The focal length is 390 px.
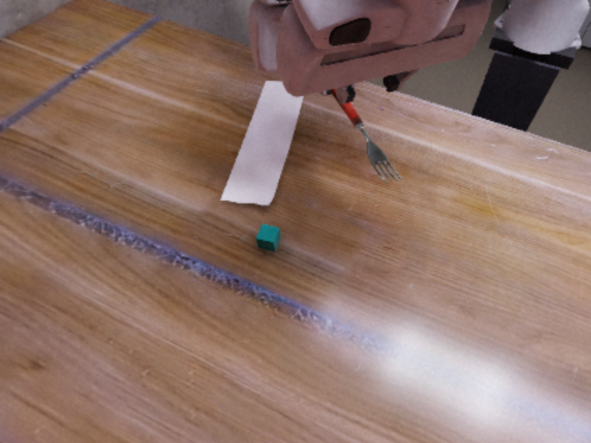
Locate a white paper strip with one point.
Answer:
[262, 181]

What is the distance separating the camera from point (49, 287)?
54.7cm

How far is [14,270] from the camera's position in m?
0.565

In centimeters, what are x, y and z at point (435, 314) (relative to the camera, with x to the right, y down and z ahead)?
(18.0, 11.8, 48.2)

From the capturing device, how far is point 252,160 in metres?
0.651

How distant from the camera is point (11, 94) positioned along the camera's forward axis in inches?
30.78

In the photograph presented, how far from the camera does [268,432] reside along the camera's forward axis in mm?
426

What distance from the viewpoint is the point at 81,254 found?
1.879 ft

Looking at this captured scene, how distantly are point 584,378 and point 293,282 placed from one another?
1.214 feet

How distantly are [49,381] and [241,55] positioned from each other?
2.122ft

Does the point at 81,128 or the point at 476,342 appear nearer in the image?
the point at 476,342

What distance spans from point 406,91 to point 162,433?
203.9cm

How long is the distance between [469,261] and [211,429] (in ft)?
1.240

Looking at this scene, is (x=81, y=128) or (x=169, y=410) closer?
(x=169, y=410)

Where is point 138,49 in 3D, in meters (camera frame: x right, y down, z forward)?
(-0.315, -0.354, 0.851)

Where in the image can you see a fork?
[378,153]

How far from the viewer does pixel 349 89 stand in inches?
16.07

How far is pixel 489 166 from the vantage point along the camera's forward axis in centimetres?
61.5

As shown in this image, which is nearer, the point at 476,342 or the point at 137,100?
the point at 476,342
